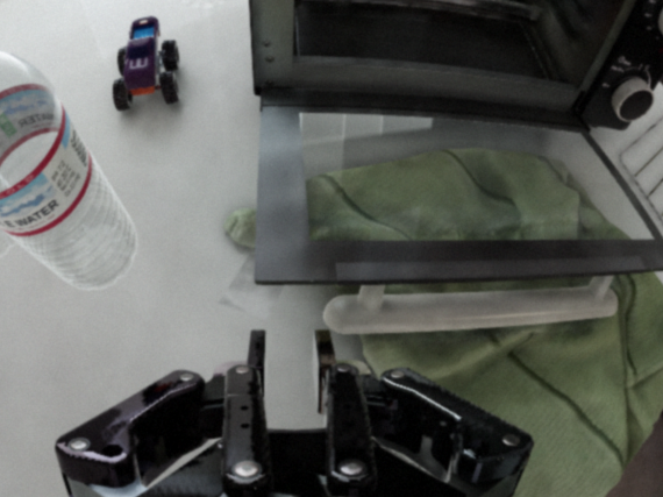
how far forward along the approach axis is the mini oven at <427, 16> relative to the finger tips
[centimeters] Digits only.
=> 22.1
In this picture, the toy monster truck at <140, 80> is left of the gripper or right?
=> left
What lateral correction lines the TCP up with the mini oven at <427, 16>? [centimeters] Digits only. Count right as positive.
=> 13.9
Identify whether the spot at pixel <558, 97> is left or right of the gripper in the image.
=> right
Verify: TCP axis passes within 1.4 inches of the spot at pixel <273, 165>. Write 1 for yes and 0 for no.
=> 0
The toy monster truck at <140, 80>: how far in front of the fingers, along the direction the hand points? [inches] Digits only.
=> 5.8
